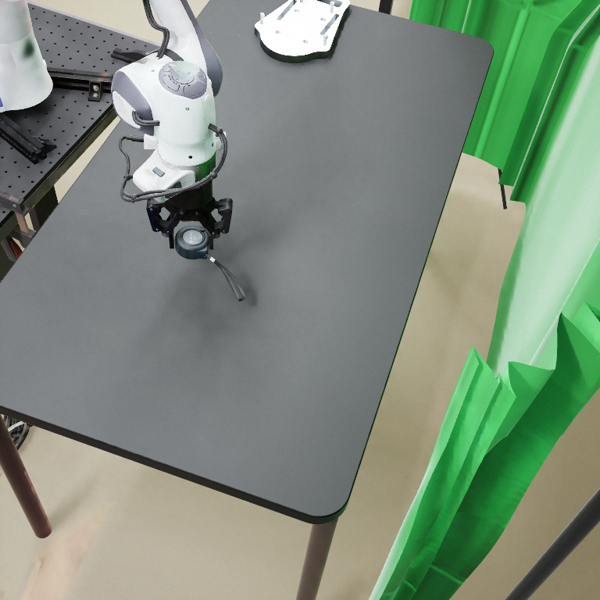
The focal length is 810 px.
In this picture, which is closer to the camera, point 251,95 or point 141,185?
point 141,185

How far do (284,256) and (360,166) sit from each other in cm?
29.2

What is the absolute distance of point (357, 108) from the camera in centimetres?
176.4

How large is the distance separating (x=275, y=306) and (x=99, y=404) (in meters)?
0.343

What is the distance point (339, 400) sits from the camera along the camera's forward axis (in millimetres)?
1320

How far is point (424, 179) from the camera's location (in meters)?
1.646

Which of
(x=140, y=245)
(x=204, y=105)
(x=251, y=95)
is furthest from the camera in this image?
(x=251, y=95)

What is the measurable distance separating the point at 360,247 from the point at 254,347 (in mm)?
302

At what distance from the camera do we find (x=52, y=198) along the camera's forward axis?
1.914 m

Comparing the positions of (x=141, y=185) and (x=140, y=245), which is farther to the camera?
(x=140, y=245)

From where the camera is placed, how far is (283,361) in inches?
53.48

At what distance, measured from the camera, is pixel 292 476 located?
48.60 inches

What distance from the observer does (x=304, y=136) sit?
66.91 inches

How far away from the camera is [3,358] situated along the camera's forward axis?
4.348ft

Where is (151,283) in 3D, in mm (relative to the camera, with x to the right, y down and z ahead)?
(-261, -30, 1439)

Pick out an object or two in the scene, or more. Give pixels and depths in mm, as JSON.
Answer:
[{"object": "tape measure", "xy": [192, 242], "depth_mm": 1401}]

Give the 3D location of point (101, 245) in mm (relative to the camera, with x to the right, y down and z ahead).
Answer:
(-362, -99, 1483)

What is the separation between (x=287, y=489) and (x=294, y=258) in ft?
1.489
